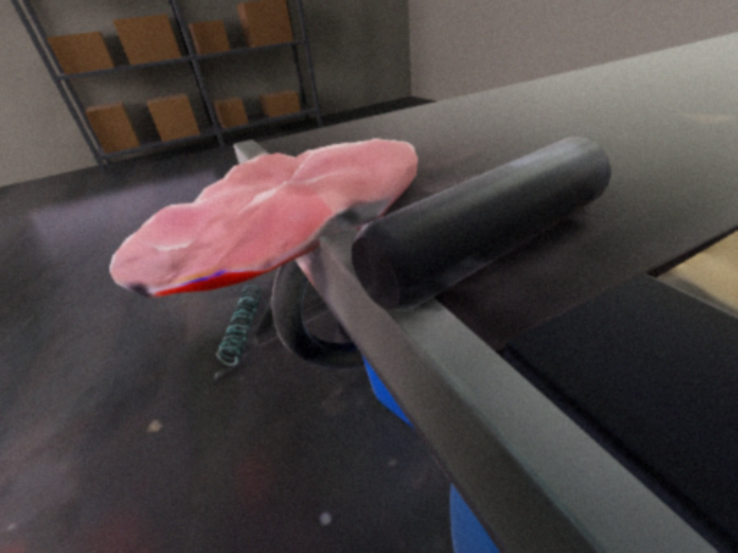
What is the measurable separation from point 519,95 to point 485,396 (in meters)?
0.444

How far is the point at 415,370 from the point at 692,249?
137 mm

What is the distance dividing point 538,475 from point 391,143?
0.734ft

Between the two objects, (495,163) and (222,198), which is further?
(495,163)

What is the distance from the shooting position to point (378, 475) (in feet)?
2.950

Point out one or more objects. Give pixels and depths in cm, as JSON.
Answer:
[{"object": "pink rag", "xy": [208, 254], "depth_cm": 18.4}, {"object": "black cylinder", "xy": [411, 238], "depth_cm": 12.7}]

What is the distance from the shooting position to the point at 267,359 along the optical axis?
1.247m

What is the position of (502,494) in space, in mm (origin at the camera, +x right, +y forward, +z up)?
(38, 106, -63)

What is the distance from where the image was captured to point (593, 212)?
0.651 feet

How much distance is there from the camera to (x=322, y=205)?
0.202 metres

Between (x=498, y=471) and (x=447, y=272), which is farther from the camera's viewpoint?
(x=447, y=272)

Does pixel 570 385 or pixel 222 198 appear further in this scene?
pixel 222 198

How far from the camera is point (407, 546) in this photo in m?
0.776

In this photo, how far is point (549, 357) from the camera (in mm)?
117

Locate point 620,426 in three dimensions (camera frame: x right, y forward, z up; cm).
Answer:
(6.5, 9.6, -3.9)

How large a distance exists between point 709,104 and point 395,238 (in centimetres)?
39.7

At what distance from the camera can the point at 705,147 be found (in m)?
0.257

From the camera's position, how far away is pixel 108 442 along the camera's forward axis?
104.8 centimetres
